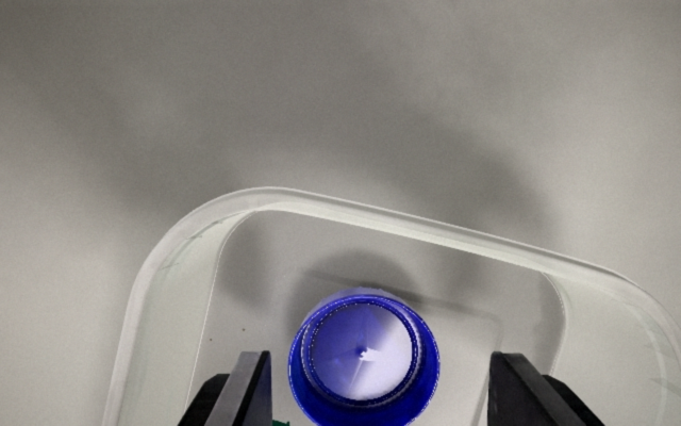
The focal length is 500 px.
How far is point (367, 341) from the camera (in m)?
0.147
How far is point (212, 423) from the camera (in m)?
0.085
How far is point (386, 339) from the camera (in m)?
0.147
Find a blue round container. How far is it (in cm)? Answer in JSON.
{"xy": [345, 378], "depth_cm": 14.9}
